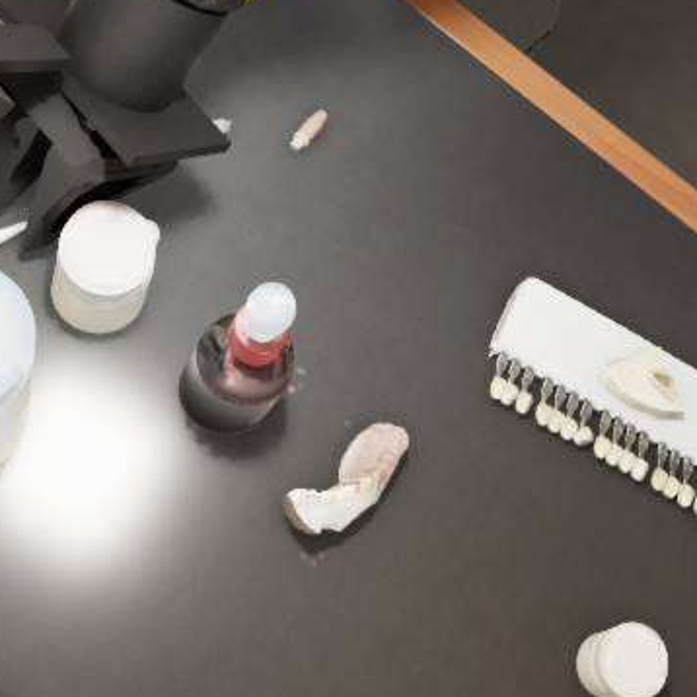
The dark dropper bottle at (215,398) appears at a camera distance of 19.0 in.
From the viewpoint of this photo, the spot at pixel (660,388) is 23.0 in away.
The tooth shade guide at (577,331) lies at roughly 23.5 in from the camera.
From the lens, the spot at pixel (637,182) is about 25.7 in away.
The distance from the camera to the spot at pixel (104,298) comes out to 19.2 in.
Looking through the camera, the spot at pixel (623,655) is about 21.0 in away.
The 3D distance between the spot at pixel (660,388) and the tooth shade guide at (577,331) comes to 2.1 in.
